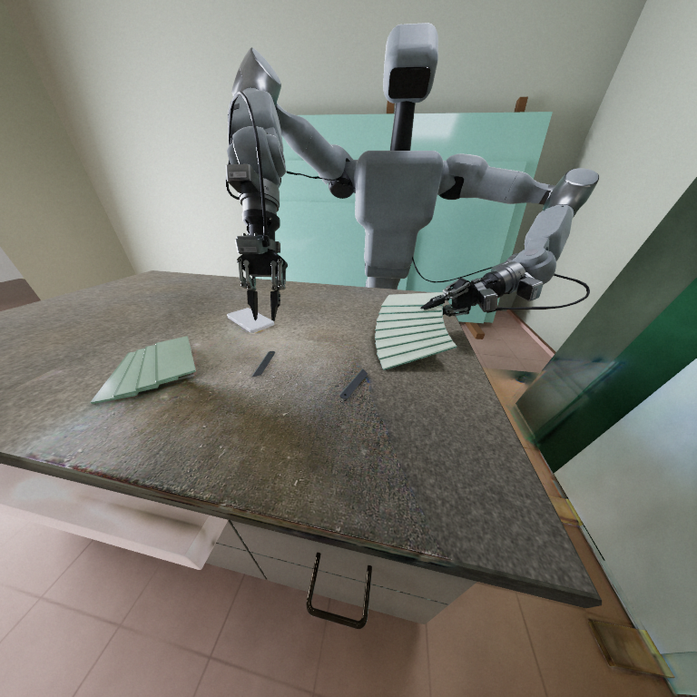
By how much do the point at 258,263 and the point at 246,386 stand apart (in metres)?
0.240

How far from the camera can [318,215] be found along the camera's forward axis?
6.716ft

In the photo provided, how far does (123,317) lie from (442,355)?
3.014 feet

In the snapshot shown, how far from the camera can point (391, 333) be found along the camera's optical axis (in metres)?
0.551

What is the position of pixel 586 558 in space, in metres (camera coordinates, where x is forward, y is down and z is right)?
(0.795, 0.743, 0.843)

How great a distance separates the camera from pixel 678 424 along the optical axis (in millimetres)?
657

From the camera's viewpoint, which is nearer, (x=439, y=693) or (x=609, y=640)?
(x=439, y=693)

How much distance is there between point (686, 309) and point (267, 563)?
4.732ft

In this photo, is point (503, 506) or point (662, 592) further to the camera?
point (662, 592)

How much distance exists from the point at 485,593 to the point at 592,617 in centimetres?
30.2

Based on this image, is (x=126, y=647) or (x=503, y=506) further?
(x=126, y=647)

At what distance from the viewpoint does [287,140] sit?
2.276ft

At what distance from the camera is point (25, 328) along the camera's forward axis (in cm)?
60.5

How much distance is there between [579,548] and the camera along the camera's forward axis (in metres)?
0.818

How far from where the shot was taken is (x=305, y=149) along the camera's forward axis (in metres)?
0.706

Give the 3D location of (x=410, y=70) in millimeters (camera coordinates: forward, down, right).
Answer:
(628, -777, 174)

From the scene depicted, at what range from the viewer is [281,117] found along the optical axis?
0.649m
